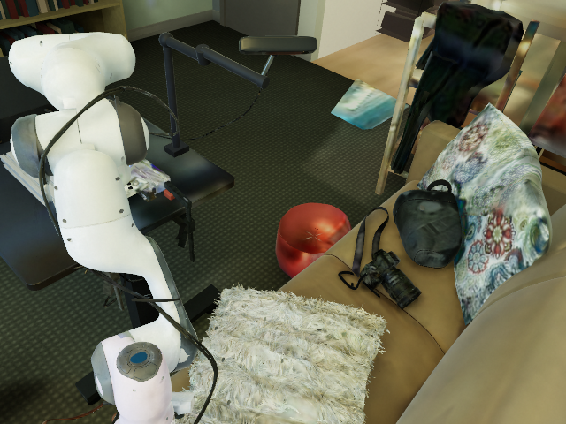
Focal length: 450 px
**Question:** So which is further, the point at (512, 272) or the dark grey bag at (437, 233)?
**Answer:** dark grey bag at (437, 233)

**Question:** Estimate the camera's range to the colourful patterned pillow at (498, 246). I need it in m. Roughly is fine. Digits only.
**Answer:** 1.3

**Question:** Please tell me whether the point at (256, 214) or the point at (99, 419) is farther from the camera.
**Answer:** point at (256, 214)

